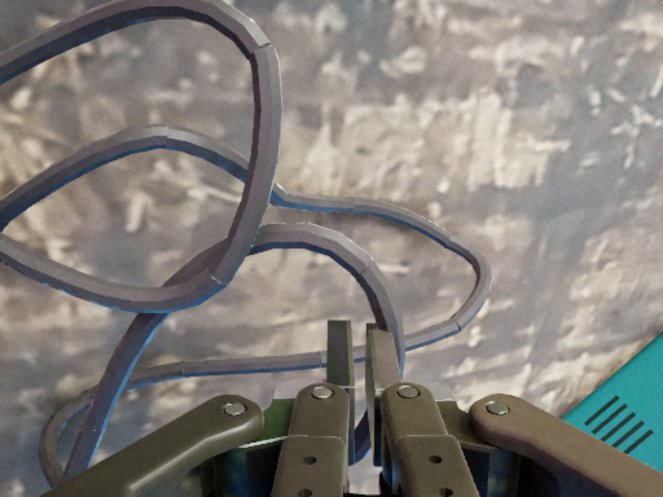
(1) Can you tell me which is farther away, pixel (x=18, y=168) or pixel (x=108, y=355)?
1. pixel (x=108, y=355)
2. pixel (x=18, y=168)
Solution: 1. pixel (x=108, y=355)
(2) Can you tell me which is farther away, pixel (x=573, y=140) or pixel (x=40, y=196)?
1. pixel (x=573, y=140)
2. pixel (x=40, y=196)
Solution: 1. pixel (x=573, y=140)
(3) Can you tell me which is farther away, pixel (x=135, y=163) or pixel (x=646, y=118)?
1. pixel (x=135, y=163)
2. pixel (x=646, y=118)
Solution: 2. pixel (x=646, y=118)
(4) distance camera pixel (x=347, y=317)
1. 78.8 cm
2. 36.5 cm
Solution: 2. 36.5 cm
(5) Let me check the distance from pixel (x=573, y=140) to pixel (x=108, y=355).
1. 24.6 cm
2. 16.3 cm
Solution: 1. 24.6 cm
